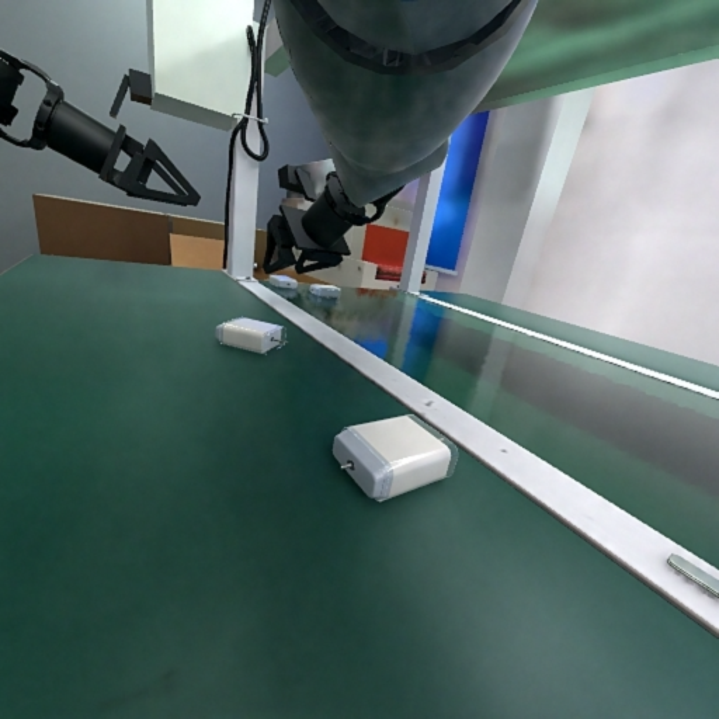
<question>Give the depth of the white rounded box @ (260, 340) relative to the camera.</question>
<answer>30.6 centimetres.</answer>
<question>How far away does the point at (344, 10) sit from the point where this was shot?</question>
<answer>9.4 centimetres.</answer>
<question>Guess how far the point at (249, 153) is from the lens.</question>
<answer>59.5 centimetres.</answer>
<question>Which sits in front relative to the camera, the point at (216, 384) or the point at (583, 584)?</question>
<answer>The point at (583, 584).</answer>
<question>The point at (129, 475) or the point at (309, 385), farther from camera?</question>
<answer>The point at (309, 385).</answer>
<question>i need the depth for the point at (528, 420)</question>
<answer>28.0 centimetres.</answer>
